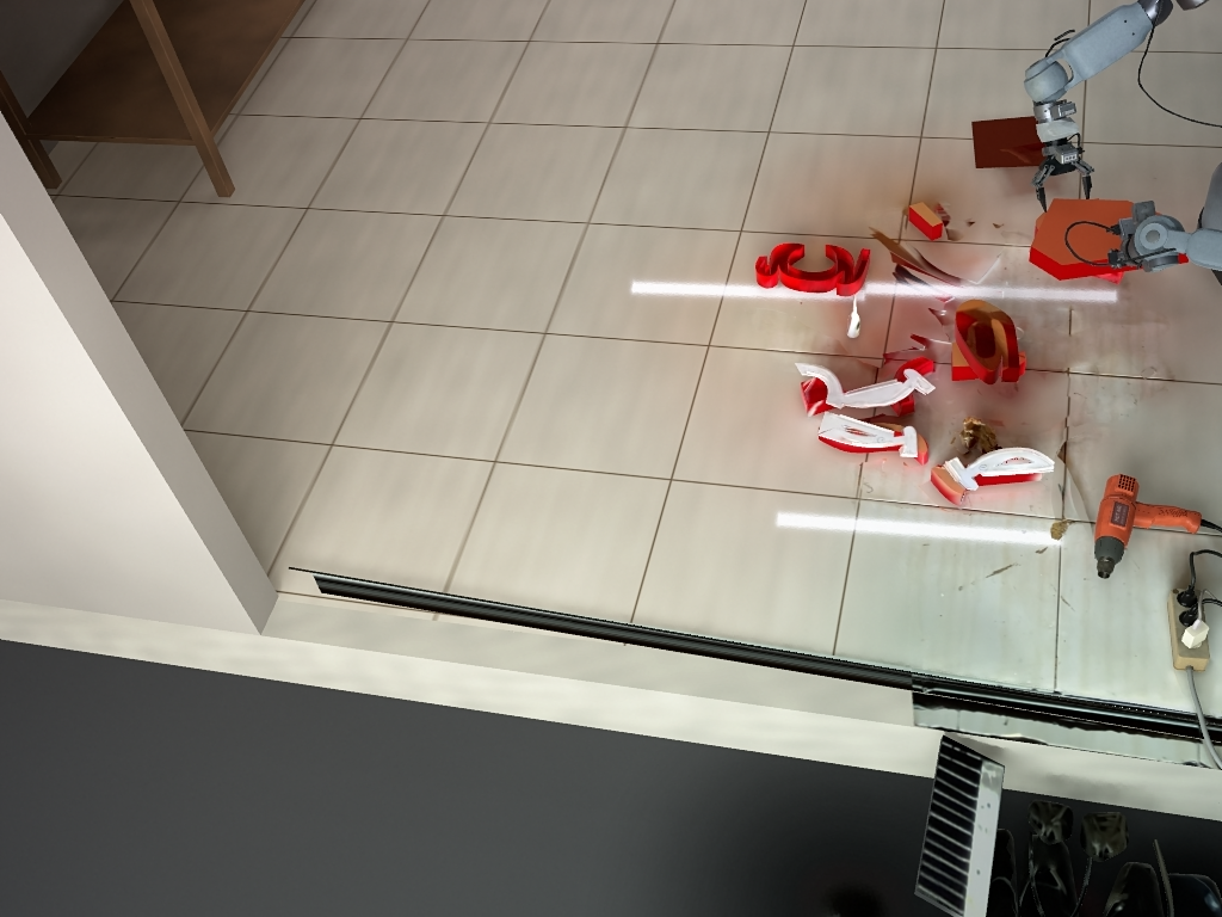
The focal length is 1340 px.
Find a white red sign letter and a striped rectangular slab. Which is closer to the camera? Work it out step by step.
White red sign letter: pixel (982, 466), depth: about 279.8 cm
Striped rectangular slab: pixel (948, 837), depth: about 235.7 cm
Compare the depths: 235.7 < 279.8
Closer: striped rectangular slab
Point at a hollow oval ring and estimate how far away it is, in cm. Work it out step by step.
Pixel: (988, 336)
Edge pixels: (957, 345), (1016, 337)
Size in the image = sqrt((1016 - 957)^2 + (345 - 337)^2) = 60 px
True size: about 12.7 cm
Distance from the camera = focal length * true size / size in the image = 1340 * 12.7 / 60 = 283.6 cm
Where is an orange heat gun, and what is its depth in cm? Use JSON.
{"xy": [1119, 505], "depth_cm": 265.4}
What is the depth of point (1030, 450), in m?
2.802
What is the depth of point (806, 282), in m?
3.248
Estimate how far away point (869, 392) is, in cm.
297.8
